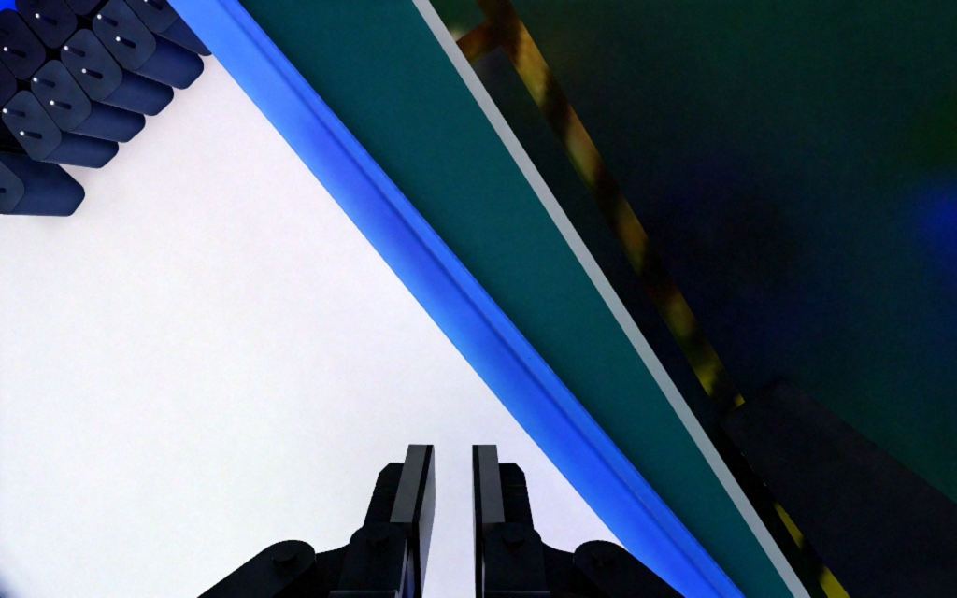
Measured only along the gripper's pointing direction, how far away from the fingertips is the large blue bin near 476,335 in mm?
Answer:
129
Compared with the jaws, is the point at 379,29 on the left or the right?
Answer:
left
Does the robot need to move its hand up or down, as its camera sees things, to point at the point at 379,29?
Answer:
up
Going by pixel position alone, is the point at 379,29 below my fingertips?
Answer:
no
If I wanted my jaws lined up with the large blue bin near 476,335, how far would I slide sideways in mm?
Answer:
6 to the right
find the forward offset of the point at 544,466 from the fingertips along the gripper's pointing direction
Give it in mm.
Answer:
188
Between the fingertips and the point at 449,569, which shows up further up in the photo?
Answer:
the fingertips
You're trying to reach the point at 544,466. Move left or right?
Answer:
right
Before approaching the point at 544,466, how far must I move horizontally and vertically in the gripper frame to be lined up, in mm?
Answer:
46 to the right, 111 down
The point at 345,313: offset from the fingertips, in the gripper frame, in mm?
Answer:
74 to the left, 27 down, 222 forward
